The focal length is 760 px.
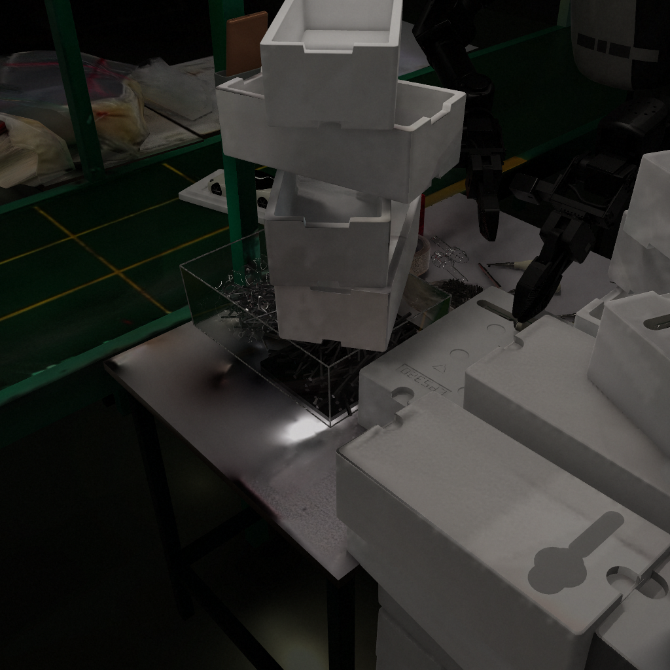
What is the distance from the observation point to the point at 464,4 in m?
1.65

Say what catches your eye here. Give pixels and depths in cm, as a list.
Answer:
- large white foam box (352, 39): 117.3 cm

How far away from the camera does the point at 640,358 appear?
0.83 metres

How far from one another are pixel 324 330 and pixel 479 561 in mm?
478

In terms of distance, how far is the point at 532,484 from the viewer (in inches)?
32.21

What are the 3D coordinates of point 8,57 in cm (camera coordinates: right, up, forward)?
(-98.8, 84.0, 231.7)

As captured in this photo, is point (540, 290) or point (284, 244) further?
point (540, 290)

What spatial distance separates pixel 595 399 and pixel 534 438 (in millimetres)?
84

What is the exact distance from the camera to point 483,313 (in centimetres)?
124.4

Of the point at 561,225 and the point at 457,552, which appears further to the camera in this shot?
the point at 561,225

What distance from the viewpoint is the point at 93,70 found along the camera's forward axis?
2.21 meters

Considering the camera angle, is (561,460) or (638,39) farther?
(638,39)

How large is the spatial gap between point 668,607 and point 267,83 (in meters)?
0.74

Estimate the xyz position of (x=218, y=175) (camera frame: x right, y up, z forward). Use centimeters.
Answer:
(-28.6, 39.2, 187.5)

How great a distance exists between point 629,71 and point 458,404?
0.91 m

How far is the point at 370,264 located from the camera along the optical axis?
3.445ft

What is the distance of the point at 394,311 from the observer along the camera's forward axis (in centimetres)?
115.4

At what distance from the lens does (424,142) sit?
1.02 meters
